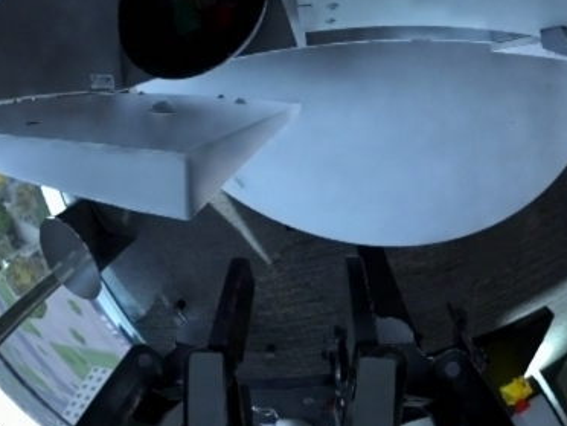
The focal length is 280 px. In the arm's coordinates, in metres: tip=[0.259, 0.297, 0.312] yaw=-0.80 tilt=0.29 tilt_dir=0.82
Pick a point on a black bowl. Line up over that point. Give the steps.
Black bowl: pixel (137, 16)
Where the gripper would land: (310, 146)
Error right in the image ≈ -0.196 m
Error up in the image ≈ 0.178 m
Image right, in the arm's axes = (cos(yaw), sin(yaw)) = (cos(-0.80), sin(-0.80)) = (0.697, -0.717)
Image up, in the arm's axes = (-sin(yaw), cos(yaw)) = (0.717, 0.697)
Move = error right × image right + error up × image up = -0.196 × (0.697, -0.717) + 0.178 × (0.717, 0.697) = (-0.009, 0.265) m
New position = tip + move = (0.259, 0.297) + (-0.009, 0.265) = (0.250, 0.562) m
Length of the move = √((-0.009)² + 0.265²) = 0.265 m
Lined up before moving (within 0.02 m)? 0.265 ≥ 0.02, so no
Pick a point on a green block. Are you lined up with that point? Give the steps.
Green block: pixel (185, 22)
Where the gripper would land: (310, 146)
Error right in the image ≈ -0.136 m
Error up in the image ≈ 0.160 m
Image right, in the arm's axes = (cos(yaw), sin(yaw)) = (cos(-0.80), sin(-0.80)) = (0.697, -0.717)
Image up, in the arm's axes = (-sin(yaw), cos(yaw)) = (0.717, 0.697)
Move = error right × image right + error up × image up = -0.136 × (0.697, -0.717) + 0.160 × (0.717, 0.697) = (0.020, 0.209) m
New position = tip + move = (0.259, 0.297) + (0.020, 0.209) = (0.279, 0.506) m
Length of the move = √(0.020² + 0.209²) = 0.210 m
Lined up (within 0.02 m)? 0.210 ≥ 0.02, so no
